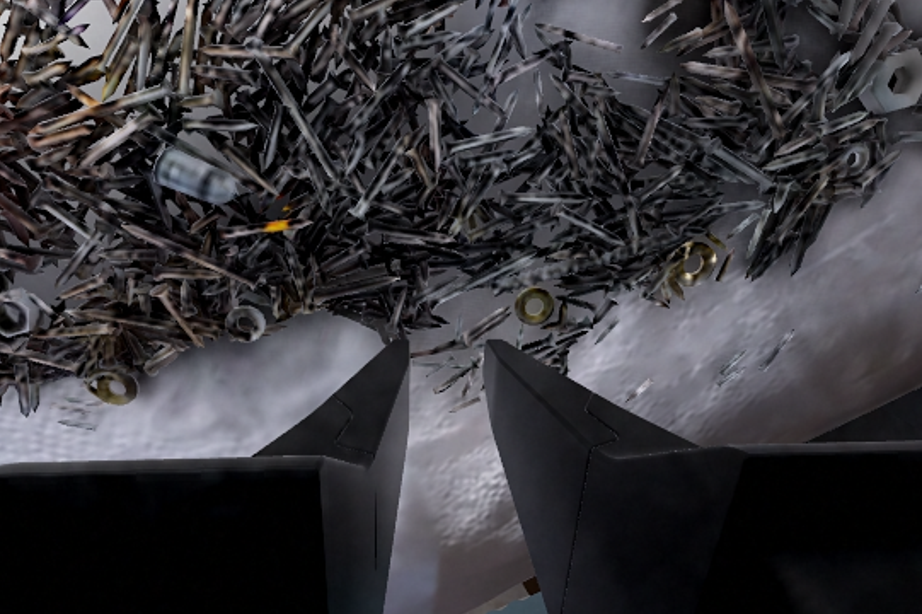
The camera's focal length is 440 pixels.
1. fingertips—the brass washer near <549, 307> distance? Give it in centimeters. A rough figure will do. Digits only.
5
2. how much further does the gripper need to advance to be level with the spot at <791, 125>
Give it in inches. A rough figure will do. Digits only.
1
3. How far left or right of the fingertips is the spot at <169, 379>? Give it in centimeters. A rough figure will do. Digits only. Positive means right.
-9
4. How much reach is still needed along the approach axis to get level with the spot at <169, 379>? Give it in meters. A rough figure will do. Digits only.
0.04
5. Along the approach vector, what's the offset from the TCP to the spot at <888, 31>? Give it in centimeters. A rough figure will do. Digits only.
3
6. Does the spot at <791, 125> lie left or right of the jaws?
right
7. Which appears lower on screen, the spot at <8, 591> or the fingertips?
the spot at <8, 591>
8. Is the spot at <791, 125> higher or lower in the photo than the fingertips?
higher
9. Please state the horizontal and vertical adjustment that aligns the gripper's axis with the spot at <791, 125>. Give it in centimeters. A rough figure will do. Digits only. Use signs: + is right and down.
[10, -6]
